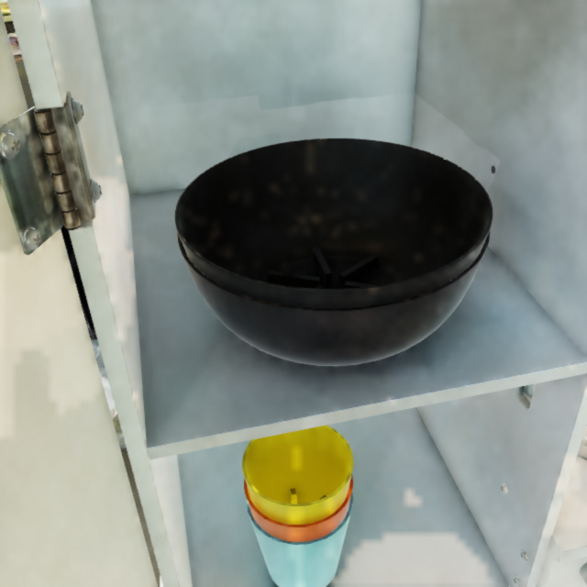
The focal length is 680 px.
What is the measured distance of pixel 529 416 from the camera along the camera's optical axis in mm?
444

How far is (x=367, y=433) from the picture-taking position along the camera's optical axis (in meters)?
0.651

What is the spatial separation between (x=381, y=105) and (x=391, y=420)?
301 mm

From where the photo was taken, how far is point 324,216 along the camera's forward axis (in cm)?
44.8

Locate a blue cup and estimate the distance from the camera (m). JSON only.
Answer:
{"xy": [320, 563], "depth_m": 0.487}

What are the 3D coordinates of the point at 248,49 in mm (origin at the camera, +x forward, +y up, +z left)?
(499, 179, 33)

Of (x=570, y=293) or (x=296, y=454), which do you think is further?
(x=296, y=454)

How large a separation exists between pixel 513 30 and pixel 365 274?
0.538 ft

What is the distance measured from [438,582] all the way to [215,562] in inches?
6.96

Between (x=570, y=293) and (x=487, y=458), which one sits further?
(x=487, y=458)

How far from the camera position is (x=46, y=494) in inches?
10.68

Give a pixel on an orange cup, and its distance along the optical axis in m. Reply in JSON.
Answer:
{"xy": [325, 529], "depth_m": 0.461}

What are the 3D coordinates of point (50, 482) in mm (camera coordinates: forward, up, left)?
(273, -76, 98)

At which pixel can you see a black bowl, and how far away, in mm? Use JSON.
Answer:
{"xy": [423, 314], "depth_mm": 323}

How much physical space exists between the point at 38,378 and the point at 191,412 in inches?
4.15

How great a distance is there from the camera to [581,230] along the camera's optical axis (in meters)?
0.355

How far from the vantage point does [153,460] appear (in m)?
0.356

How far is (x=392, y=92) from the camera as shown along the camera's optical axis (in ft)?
1.784

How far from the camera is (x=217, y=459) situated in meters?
0.631

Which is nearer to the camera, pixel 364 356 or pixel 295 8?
pixel 364 356
